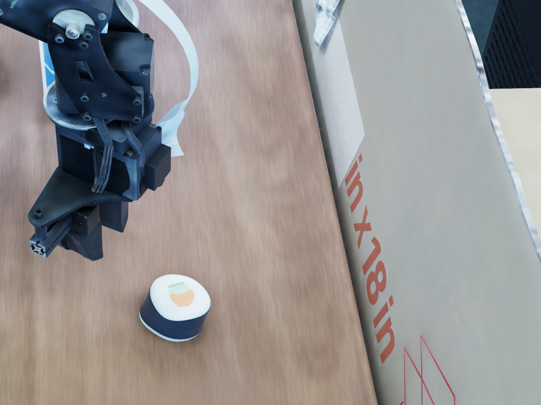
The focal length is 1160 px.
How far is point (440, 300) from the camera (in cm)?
63.5
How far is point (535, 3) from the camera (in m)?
1.36
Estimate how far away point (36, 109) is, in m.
0.80
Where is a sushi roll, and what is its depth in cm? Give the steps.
Position in the image: (188, 306)
Edge pixels: (161, 337), (191, 278)
Apparent span = sqrt((191 - 161)**2 + (337 - 278)**2) = 66 px
Real span ~ 4.0 cm
Distance from the camera = focal length * real span / apparent span = 1160 * 4.0 / 66 = 70.3 cm
